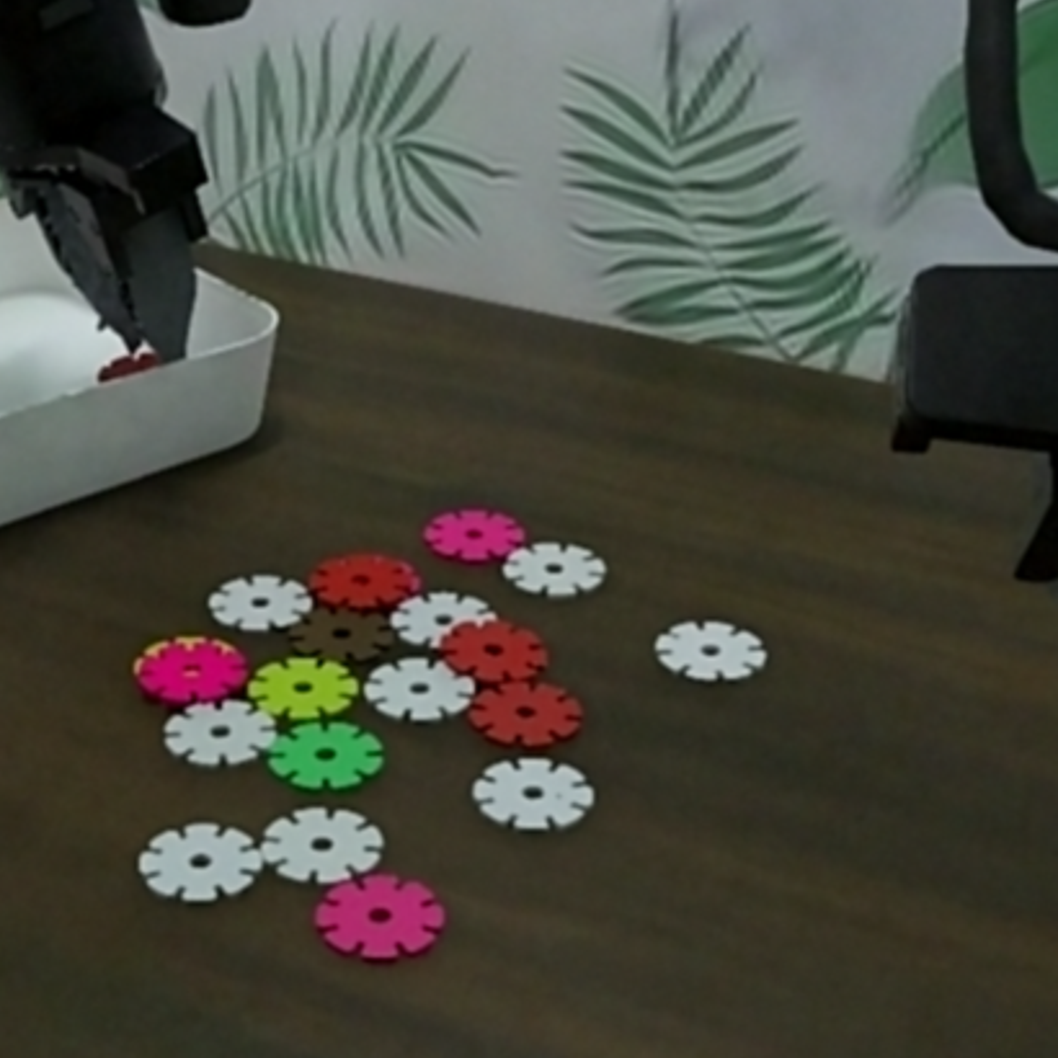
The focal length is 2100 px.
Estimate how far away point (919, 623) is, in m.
0.639
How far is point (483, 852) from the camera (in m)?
0.552
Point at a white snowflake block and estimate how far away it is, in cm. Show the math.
Pixel: (736, 651)
Edge pixels: (656, 654), (765, 654)
Span in pixels = 765 - 656 = 109 px
Physical span ≈ 3.2 cm
Depth = focal length · physical span / span in pixels = 2100 · 3.2 / 109 = 61.7 cm
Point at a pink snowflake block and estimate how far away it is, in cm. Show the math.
Pixel: (416, 912)
Edge pixels: (315, 918), (443, 918)
Span in pixels = 443 - 315 = 128 px
Physical span ≈ 3.2 cm
Depth = focal length · physical span / span in pixels = 2100 · 3.2 / 128 = 52.5 cm
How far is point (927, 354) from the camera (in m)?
0.319
